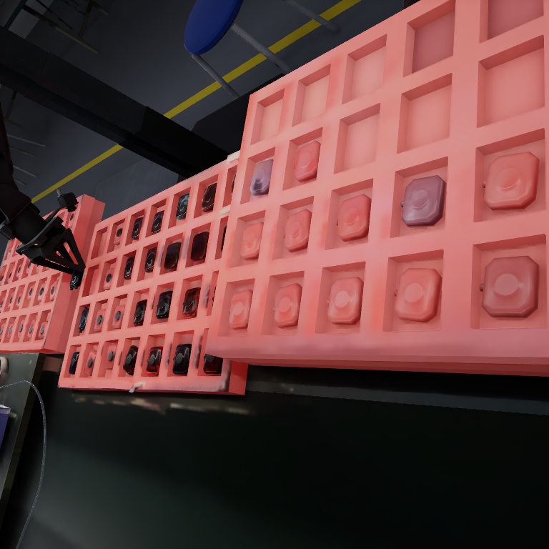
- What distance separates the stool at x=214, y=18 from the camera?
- 165.3 cm
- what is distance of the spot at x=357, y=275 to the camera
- 43.4 cm
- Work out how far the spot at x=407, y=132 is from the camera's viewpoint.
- 44.1 cm
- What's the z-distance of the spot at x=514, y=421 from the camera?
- 36.9 cm
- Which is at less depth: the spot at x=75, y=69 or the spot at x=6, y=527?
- the spot at x=6, y=527
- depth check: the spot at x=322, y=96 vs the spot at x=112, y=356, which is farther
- the spot at x=112, y=356
